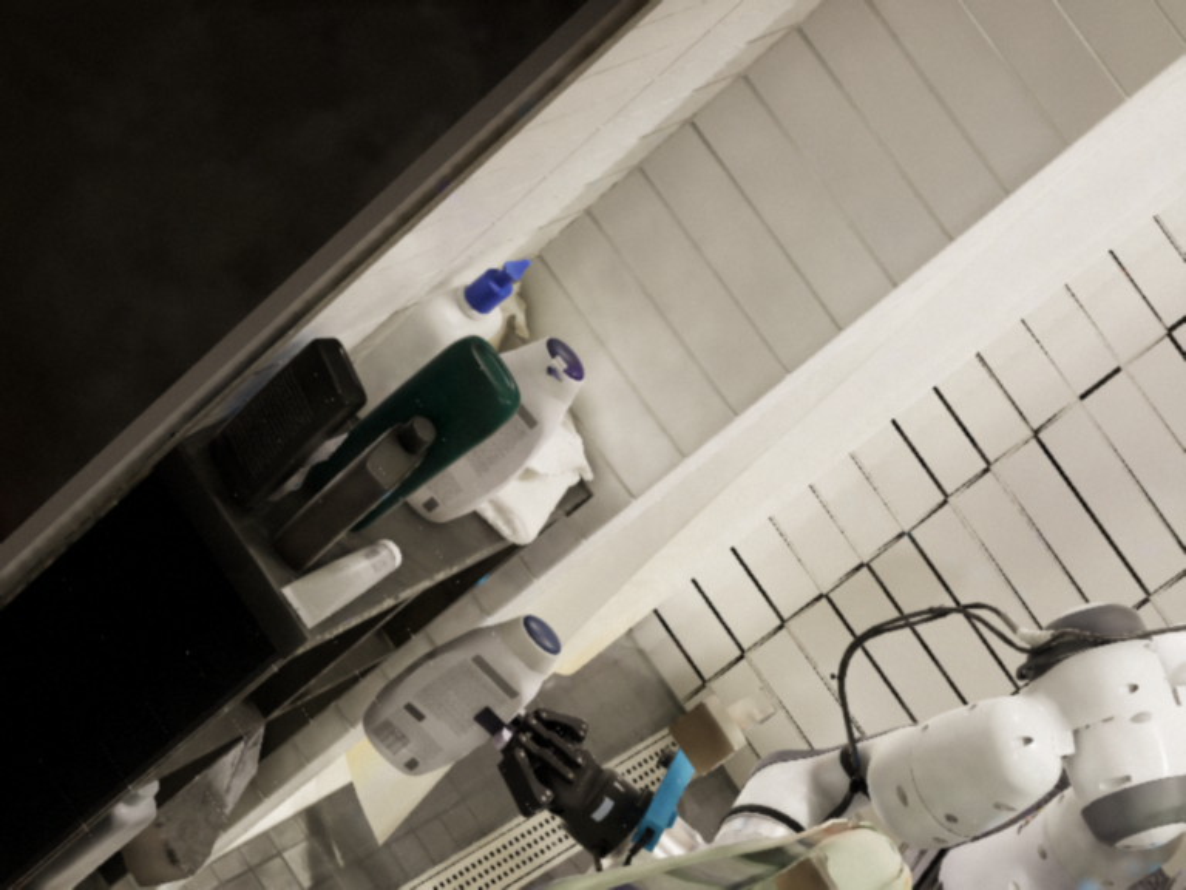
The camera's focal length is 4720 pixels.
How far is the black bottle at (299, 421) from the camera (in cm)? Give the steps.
Real span ≈ 7.3 cm
Edge pixels: (263, 384), (322, 445)
Span in the image = √((322 - 263)² + (445 - 384)²) = 85 px
Depth = focal length · real span / span in the image = 4720 · 7.3 / 85 = 405.4 cm
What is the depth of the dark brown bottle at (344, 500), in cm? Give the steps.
Real span ≈ 14.7 cm
Edge pixels: (281, 558), (402, 449)
Span in the image = √((402 - 281)² + (558 - 449)²) = 163 px
Depth = focal length · real span / span in the image = 4720 · 14.7 / 163 = 425.7 cm
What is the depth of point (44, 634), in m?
4.216
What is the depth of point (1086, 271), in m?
5.312
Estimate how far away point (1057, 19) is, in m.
3.985
